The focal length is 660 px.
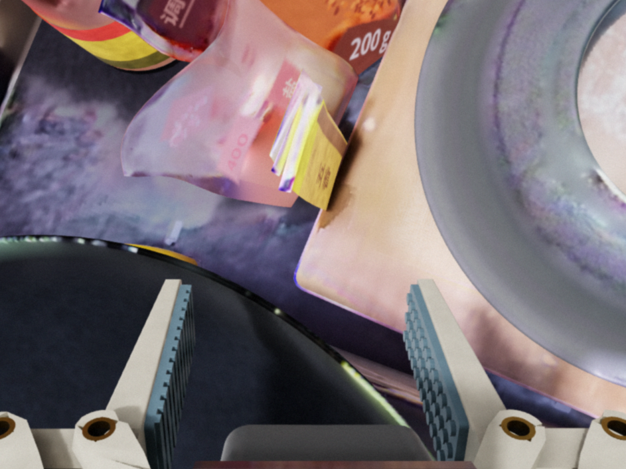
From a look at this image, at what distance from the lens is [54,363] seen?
11.83 inches

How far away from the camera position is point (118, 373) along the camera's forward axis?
299mm

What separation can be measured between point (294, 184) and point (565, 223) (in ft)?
0.500

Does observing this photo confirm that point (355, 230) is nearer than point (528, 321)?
No

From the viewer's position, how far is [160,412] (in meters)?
0.135

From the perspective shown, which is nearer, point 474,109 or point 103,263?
point 103,263

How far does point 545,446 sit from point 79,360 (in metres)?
0.229

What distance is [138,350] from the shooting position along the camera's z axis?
150 mm

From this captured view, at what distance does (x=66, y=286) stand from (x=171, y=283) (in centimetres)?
11.6

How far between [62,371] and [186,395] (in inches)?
2.34

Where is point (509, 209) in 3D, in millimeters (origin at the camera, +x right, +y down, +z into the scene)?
(112, -14, 386)

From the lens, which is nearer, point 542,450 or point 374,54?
point 542,450

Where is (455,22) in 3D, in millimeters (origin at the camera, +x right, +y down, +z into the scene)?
(92, -138, 434)

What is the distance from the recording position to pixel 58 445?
0.122m

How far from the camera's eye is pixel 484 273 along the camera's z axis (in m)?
0.414

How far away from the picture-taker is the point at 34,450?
0.376ft

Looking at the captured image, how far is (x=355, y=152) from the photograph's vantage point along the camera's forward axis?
0.438 meters

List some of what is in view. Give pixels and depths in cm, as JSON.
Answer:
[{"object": "small yellow spice carton", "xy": [302, 166], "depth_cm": 34.6}, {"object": "wooden board", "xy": [373, 184], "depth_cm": 43.4}]
